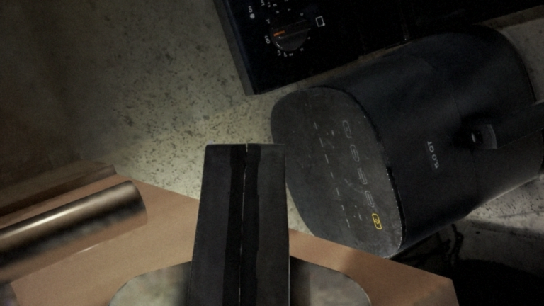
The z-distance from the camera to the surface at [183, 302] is seventy millimetres.
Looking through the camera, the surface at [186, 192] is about seven hundred eighty-two millimetres away.
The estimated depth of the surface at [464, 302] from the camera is six hundred ninety-one millimetres.
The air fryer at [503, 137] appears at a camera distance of six hundred seventeen millimetres.
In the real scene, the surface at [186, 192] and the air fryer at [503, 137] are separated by four hundred sixty millimetres, point to point.
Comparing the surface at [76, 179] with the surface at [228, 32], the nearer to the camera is the surface at [76, 179].
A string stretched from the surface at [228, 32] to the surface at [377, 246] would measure three hundred sixty-nine millimetres.
